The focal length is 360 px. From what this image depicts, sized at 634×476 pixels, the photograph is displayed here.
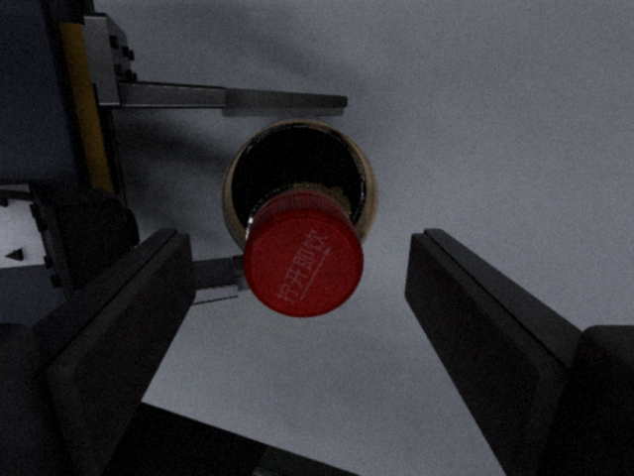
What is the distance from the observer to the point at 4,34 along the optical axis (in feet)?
0.309

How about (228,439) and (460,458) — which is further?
(228,439)

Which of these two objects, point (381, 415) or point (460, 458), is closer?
point (381, 415)

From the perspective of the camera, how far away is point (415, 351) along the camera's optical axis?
0.966 feet

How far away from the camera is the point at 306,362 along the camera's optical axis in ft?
0.960

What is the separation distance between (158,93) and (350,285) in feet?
0.300

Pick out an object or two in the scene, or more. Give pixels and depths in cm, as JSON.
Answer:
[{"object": "red plastic bottle cap", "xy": [286, 239], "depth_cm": 8.2}]

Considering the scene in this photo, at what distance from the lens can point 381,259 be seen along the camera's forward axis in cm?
26.4

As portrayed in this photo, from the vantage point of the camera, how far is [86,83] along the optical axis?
10.8cm

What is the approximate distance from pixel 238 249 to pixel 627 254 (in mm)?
281

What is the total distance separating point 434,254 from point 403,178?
179 millimetres

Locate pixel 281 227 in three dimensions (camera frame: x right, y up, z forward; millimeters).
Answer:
(-8, 2, 81)

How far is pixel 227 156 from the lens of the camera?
0.760ft

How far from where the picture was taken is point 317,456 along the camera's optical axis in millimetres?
330

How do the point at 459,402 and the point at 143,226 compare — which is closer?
the point at 143,226

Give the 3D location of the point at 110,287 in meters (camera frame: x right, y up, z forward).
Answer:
(-0.034, -0.008, 0.056)

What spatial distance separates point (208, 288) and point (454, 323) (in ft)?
0.357

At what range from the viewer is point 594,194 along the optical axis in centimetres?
25.6
